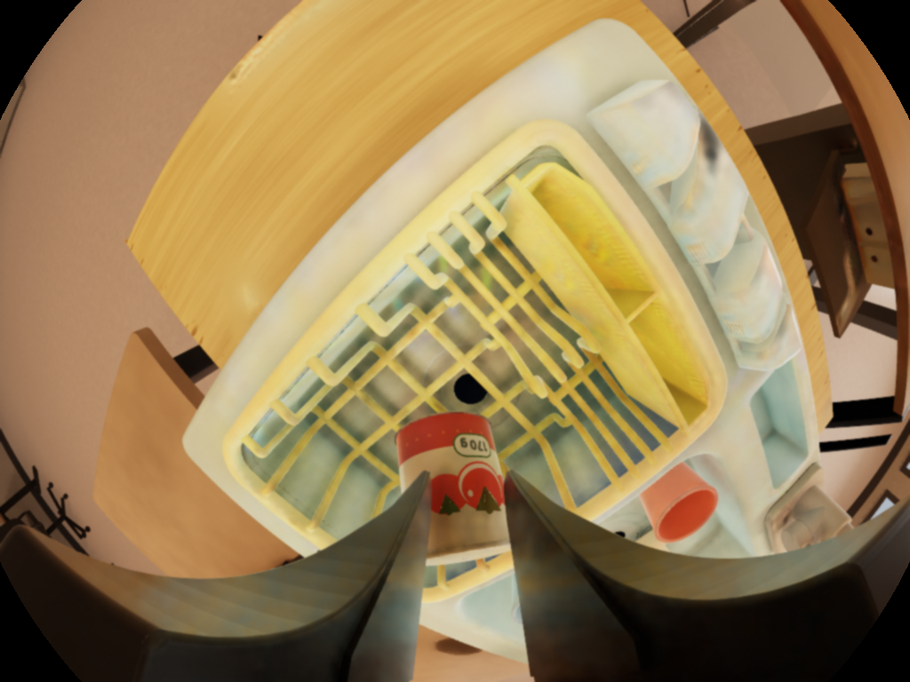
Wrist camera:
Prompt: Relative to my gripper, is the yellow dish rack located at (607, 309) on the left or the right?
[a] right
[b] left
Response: a

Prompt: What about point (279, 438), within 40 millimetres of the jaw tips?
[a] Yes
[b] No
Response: b

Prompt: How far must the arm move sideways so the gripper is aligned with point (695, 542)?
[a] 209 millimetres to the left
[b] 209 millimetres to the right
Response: b

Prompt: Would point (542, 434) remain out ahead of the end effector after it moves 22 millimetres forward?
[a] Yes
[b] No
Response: a

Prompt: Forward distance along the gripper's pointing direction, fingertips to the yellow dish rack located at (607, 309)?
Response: 22 millimetres

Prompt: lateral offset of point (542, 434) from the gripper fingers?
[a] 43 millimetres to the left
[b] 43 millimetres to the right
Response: b

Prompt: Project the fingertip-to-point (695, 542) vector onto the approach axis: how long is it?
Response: 9 millimetres

